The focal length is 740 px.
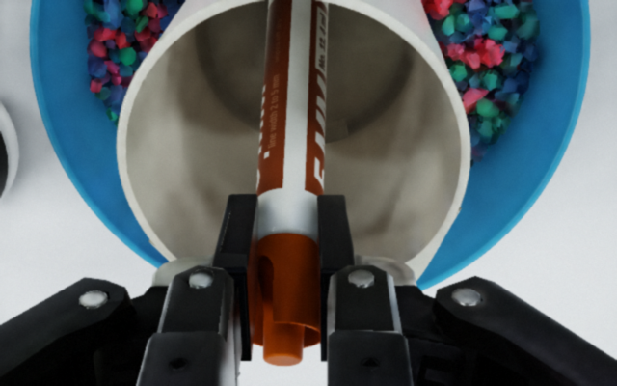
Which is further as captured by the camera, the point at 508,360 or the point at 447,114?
the point at 447,114

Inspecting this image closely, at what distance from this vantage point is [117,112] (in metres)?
0.26

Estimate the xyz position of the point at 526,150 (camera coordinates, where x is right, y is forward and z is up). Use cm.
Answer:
(7.6, 25.6, 1.5)

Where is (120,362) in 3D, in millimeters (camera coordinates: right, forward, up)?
(-33, 129, -30)

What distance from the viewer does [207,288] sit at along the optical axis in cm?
13.1

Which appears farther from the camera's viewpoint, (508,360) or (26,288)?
(26,288)

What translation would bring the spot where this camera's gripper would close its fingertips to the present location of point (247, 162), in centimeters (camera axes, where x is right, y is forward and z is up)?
(-1.5, 6.1, 1.9)

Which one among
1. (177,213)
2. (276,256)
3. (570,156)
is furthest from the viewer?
(570,156)

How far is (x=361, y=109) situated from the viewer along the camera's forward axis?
26.4cm

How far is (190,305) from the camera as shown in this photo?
12.6 cm

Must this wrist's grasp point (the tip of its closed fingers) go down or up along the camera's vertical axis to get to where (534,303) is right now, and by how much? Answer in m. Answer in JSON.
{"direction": "down", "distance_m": 0.043}

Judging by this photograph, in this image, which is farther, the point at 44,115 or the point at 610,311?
the point at 610,311

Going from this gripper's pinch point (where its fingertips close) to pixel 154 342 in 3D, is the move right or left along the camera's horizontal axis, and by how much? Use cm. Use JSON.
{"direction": "left", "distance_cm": 1.8}

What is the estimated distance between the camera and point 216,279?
0.13 metres

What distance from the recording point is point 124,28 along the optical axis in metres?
0.25

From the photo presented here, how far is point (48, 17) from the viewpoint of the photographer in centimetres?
23.1

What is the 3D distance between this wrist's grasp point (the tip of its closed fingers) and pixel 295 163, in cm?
1.7

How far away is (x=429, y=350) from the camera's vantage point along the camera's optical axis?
0.420ft

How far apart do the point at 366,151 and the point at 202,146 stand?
0.06 m

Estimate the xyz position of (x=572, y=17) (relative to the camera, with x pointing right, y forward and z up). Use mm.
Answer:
(82, 229, 54)

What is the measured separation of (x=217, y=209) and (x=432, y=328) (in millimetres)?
94

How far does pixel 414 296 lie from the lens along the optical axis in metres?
0.14

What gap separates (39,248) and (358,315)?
251mm

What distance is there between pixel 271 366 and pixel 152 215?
0.20m

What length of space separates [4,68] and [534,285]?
9.91 inches

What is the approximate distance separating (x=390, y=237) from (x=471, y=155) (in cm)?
9.6

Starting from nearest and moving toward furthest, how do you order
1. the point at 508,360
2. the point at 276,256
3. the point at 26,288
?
the point at 508,360 → the point at 276,256 → the point at 26,288
